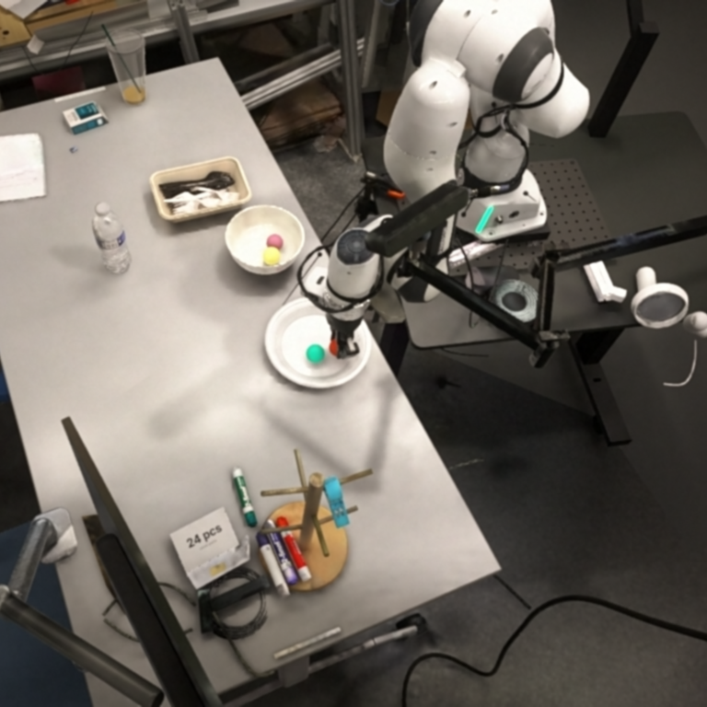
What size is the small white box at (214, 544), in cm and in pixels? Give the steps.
Real size ≈ 10.8 cm
Edge pixels: (181, 562), (234, 534)
Apparent size = sqrt((234 - 181)^2 + (562 - 534)^2) = 60 px
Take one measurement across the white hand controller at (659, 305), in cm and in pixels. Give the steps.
Real size ≈ 10.7 cm
Edge pixels: (638, 291), (681, 319)
Apparent size = sqrt((681 - 638)^2 + (319 - 291)^2) = 51 px
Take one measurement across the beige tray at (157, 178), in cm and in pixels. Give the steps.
Real size ≈ 22.2 cm
Edge pixels: (155, 199), (246, 179)
Apparent size = sqrt((246 - 155)^2 + (199 - 179)^2) = 93 px
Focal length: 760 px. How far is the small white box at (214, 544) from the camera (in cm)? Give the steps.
Distance from the camera = focal length * real size / apparent size = 760 * 10.8 / 60 = 136.8 cm
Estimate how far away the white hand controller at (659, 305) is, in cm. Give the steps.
Distance from the camera = focal length * real size / apparent size = 760 * 10.7 / 51 = 159.5 cm
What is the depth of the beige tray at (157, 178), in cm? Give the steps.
Distance from the camera = focal length * real size / apparent size = 760 * 22.2 / 93 = 181.4 cm
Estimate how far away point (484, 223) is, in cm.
160.5
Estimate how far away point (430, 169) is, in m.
1.158
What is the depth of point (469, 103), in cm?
143.2
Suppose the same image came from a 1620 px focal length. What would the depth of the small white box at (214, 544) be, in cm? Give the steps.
Distance from the camera = focal length * real size / apparent size = 1620 * 10.8 / 60 = 291.6 cm
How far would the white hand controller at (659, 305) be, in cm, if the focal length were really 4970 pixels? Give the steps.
Distance from the camera = focal length * real size / apparent size = 4970 * 10.7 / 51 = 1042.7 cm
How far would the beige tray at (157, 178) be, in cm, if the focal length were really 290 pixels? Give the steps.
Distance from the camera = focal length * real size / apparent size = 290 * 22.2 / 93 = 69.2 cm
